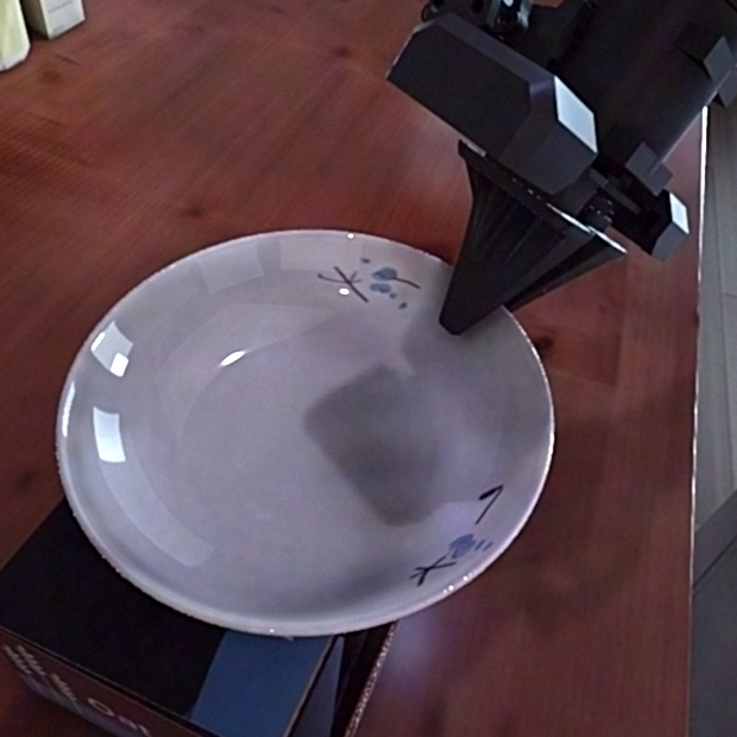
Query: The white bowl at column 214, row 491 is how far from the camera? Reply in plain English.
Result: Estimated at 0.265 metres.
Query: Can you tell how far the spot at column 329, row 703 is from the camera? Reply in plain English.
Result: Roughly 0.250 metres from the viewpoint.
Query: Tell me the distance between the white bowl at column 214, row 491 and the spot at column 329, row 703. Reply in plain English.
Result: Best guess: 0.085 metres.
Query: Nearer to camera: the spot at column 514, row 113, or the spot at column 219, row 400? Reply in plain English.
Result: It looks like the spot at column 514, row 113 is nearer.
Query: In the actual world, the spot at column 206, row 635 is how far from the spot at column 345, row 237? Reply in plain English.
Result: Estimated: 0.171 metres.
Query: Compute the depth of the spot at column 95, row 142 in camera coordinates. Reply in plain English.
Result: I'd estimate 0.583 metres.
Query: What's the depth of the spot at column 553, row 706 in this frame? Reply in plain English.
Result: It's about 0.336 metres away.
